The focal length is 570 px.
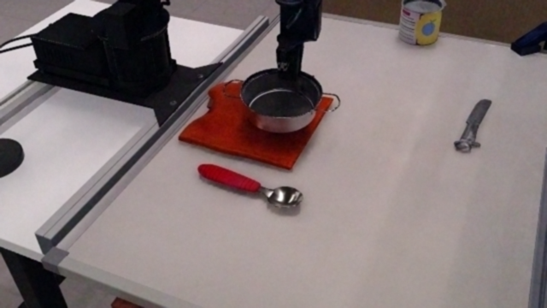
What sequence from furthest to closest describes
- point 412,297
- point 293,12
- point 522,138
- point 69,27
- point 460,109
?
point 69,27 > point 460,109 > point 522,138 > point 293,12 > point 412,297

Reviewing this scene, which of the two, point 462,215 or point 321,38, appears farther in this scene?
point 321,38

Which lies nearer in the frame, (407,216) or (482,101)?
(407,216)

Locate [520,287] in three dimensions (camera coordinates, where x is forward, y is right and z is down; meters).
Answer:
(0.541, 0.232, 0.126)

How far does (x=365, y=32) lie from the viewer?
0.94 meters

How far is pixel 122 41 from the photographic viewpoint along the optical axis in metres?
0.73

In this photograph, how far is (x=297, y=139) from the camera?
711 mm

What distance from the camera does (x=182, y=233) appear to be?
0.61m

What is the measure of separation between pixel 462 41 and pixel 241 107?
1.290ft

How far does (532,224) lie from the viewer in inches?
23.76

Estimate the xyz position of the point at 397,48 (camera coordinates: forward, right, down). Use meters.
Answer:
(0.898, 0.194, -0.165)

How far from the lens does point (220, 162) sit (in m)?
0.69

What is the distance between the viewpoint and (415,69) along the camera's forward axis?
0.85m

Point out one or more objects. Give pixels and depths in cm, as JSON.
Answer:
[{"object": "grey knife", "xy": [468, 134], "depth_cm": 71.6}, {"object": "silver metal pot", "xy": [285, 110], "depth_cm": 71.8}, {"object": "red handled utensil", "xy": [244, 183], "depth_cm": 64.6}]

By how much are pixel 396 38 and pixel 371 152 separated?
0.972 feet

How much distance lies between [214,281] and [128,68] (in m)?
0.35

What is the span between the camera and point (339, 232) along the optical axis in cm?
60.2

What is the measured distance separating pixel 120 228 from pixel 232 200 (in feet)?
0.41
